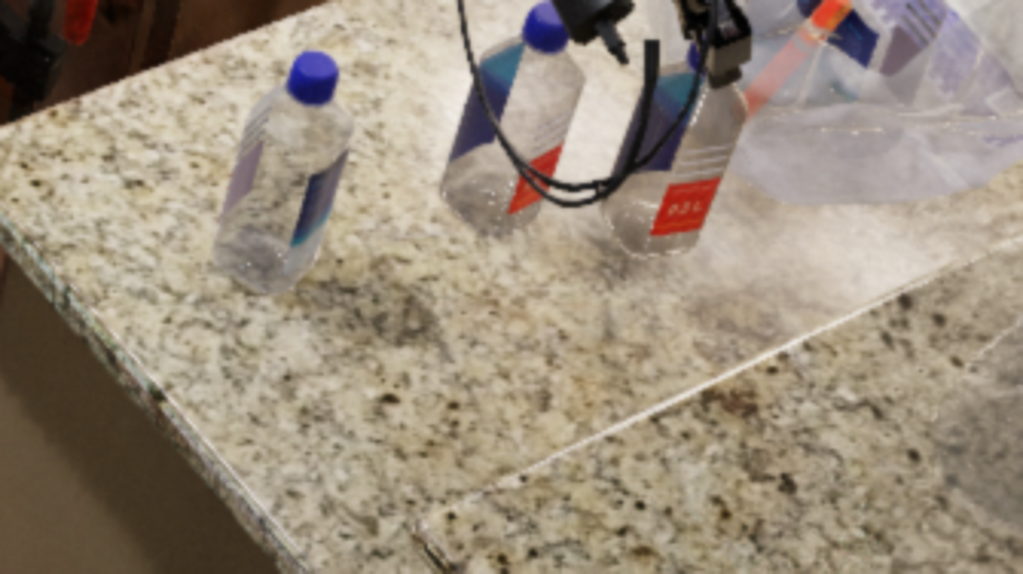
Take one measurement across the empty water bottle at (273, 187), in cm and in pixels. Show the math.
Actual span ≈ 7.1 cm
Endpoints: (229, 175), (332, 203)
Apparent span = √((332 - 229)² + (203 - 175)²) = 107 px
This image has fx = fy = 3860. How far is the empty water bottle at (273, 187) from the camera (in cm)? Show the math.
Depth = focal length × actual span / apparent span = 3860 × 7.1 / 107 = 256.1 cm
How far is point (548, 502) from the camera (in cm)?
229.4
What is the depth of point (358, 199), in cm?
261.1
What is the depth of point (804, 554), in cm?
230.3
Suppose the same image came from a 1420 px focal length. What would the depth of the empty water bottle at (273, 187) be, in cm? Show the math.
Depth = focal length × actual span / apparent span = 1420 × 7.1 / 107 = 94.2 cm
